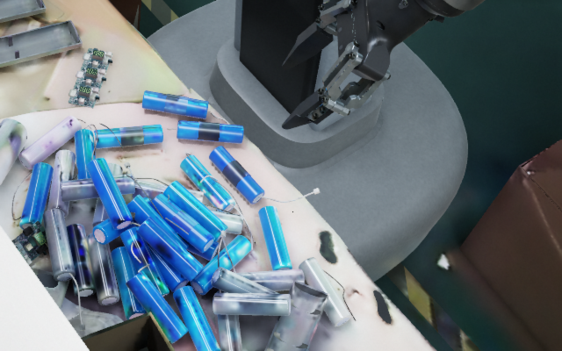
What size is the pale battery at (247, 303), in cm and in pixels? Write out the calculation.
True span ≈ 6.5 cm
Edge pixels: (212, 303), (290, 305)
Apparent span = √((290 - 212)² + (305 - 303)²) = 78 px
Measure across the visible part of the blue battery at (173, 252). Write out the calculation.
True span ≈ 6.4 cm
Edge pixels: (142, 223), (197, 274)
Apparent span = √((197 - 142)² + (274 - 223)²) = 75 px
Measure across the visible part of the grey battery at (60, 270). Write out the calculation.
True span ≈ 1.8 cm
Edge pixels: (52, 272), (74, 268)
Apparent span = √((74 - 52)² + (272 - 268)²) = 22 px
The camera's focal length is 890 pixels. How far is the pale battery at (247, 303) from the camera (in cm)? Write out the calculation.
Distance = focal length · true span / apparent span = 890 · 6.5 / 78 = 74.2 cm
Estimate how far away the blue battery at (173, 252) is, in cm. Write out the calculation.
Distance = focal length · true span / apparent span = 890 · 6.4 / 75 = 75.9 cm
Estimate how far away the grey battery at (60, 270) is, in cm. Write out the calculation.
Distance = focal length · true span / apparent span = 890 · 1.8 / 22 = 72.8 cm
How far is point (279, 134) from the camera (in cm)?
132.9
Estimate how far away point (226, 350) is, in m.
0.733
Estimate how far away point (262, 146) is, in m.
1.370
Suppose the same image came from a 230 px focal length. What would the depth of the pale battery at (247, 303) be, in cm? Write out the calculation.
Distance = focal length · true span / apparent span = 230 · 6.5 / 78 = 19.2 cm
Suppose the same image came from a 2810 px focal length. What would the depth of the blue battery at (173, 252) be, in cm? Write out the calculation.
Distance = focal length · true span / apparent span = 2810 · 6.4 / 75 = 239.8 cm
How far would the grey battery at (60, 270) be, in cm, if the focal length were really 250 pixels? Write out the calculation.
Distance = focal length · true span / apparent span = 250 · 1.8 / 22 = 20.5 cm
